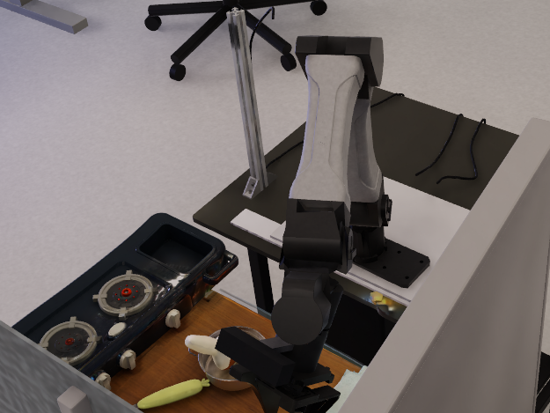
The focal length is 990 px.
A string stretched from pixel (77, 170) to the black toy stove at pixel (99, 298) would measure 5.0 feet.
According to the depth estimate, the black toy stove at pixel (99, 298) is 4.7 feet from the camera.
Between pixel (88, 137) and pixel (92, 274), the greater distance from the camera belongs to pixel (88, 137).
